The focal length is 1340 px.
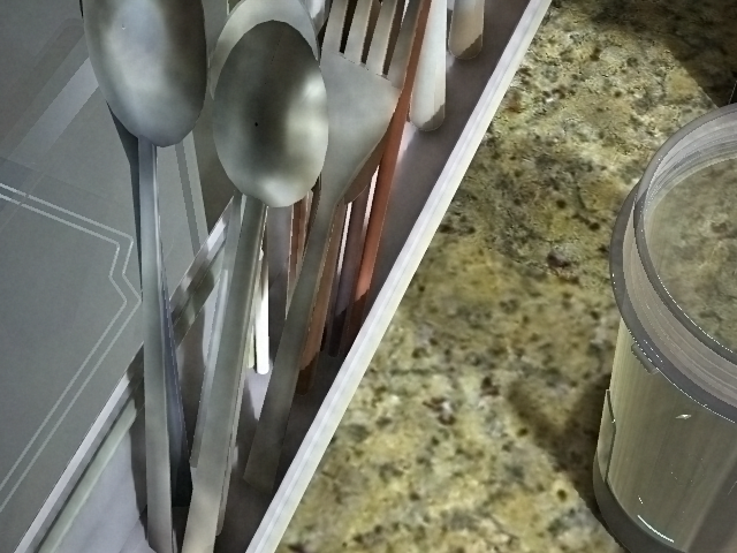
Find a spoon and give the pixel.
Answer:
(261, 83)

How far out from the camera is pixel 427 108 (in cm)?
50.3

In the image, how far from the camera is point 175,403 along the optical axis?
404mm

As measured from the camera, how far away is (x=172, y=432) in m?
0.409

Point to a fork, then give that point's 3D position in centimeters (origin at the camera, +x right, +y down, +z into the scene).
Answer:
(348, 88), at (-0.5, -4.9, 34.6)

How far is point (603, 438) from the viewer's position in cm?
45.0

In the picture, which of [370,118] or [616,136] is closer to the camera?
[370,118]

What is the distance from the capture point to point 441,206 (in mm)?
470

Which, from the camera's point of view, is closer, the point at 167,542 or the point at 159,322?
the point at 159,322

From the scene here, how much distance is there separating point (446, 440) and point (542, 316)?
68 mm

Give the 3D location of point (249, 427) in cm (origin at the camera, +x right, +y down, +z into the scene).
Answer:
(-3.9, 5.0, 44.2)

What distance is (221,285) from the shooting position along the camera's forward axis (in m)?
0.391

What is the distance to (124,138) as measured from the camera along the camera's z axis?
0.360 meters

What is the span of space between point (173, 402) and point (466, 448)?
138 millimetres

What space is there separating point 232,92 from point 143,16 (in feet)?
0.090

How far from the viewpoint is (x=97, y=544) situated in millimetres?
411

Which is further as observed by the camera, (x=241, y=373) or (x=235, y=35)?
(x=241, y=373)

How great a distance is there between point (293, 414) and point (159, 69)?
6.26 inches

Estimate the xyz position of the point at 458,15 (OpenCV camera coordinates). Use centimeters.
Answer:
(3.5, -10.1, 51.7)

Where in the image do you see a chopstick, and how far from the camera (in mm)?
(362, 199), 420 mm
